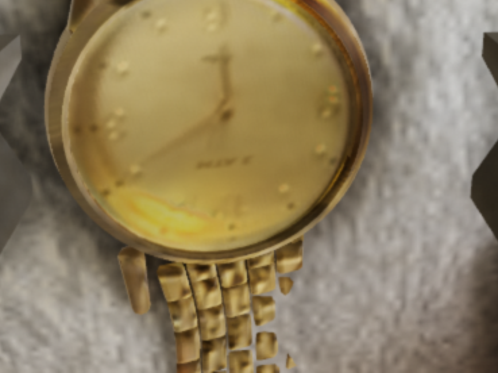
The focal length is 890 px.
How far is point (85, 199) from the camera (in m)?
0.11
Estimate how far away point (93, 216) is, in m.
0.11
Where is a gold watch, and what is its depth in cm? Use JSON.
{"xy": [227, 127], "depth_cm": 11.1}
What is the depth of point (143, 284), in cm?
12.4
